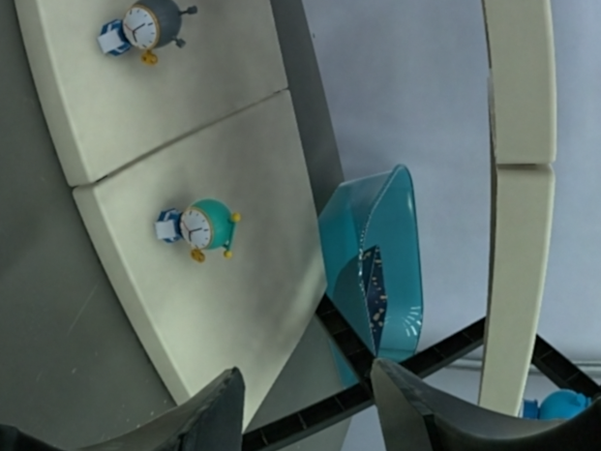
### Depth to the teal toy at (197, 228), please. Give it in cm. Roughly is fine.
About 22 centimeters

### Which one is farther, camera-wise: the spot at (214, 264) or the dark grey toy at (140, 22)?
The spot at (214, 264)

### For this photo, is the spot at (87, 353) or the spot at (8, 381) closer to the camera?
The spot at (8, 381)

